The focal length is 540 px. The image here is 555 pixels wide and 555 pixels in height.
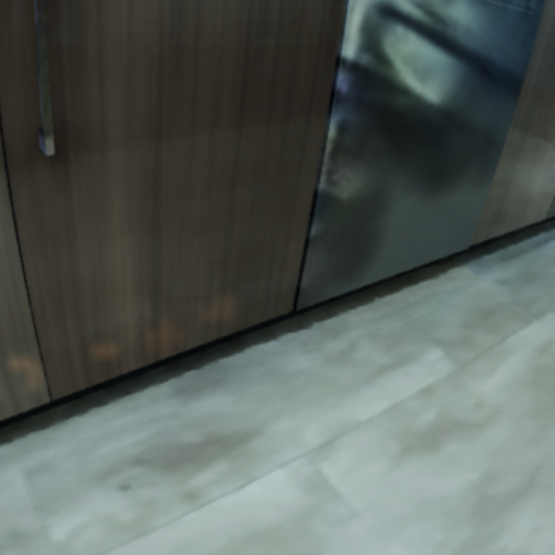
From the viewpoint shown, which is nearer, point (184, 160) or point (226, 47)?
point (226, 47)

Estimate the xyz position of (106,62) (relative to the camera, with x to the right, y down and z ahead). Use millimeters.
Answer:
(-194, -258, 582)

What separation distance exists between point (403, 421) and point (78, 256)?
0.686 metres

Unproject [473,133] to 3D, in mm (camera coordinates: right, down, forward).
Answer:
(431, -325, 1122)

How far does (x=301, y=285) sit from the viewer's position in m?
1.043

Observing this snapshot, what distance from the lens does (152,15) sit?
585 mm

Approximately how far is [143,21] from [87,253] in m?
0.318

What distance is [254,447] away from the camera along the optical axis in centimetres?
92.4

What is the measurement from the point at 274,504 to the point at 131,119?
62.8 cm

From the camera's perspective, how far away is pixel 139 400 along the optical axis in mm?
973

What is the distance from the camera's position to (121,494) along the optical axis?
0.804m

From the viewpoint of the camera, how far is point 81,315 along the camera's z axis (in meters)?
0.759

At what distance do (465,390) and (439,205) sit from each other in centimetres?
41.6

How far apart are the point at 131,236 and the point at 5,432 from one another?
17.89 inches

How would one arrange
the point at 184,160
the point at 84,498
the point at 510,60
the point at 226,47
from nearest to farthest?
the point at 226,47 < the point at 184,160 < the point at 84,498 < the point at 510,60

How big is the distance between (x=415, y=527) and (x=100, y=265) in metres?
0.662

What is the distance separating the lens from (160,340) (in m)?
0.892

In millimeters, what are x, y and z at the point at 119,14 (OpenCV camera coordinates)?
(-173, -309, 559)

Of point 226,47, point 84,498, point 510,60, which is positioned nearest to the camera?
point 226,47

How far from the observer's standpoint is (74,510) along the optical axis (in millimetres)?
763

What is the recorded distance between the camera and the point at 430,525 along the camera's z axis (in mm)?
833

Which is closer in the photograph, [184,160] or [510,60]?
[184,160]
